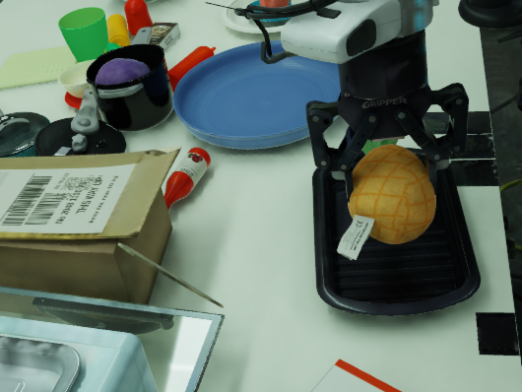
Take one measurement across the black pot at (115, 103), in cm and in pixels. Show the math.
True span ~ 10.9 cm
Edges: (95, 99), (167, 69)
Span in the image = sqrt((167 - 95)**2 + (99 - 69)**2) = 78 px
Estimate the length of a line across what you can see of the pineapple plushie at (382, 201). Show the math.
True span ~ 7.9 cm
Edges: (350, 195), (435, 211)
Span in the image = sqrt((435 - 350)**2 + (211 - 195)**2) = 86 px
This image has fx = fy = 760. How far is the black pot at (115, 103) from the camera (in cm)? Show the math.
Distance from the camera = focal length * true span / span in the image = 760 * 10.9 / 78 = 106.2 cm
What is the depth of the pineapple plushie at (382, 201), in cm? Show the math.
Distance from the camera = focal length * true span / span in the image = 760 * 7.9 / 86 = 69.8 cm
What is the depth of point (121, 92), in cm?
100.3
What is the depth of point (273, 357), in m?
0.717
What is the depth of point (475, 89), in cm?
100.5
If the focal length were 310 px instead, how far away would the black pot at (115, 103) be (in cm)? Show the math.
Distance from the camera = focal length * true span / span in the image = 310 * 10.9 / 78 = 43.3 cm
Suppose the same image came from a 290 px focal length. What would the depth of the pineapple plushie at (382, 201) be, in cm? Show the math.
Distance from the camera = focal length * true span / span in the image = 290 * 7.9 / 86 = 26.6 cm
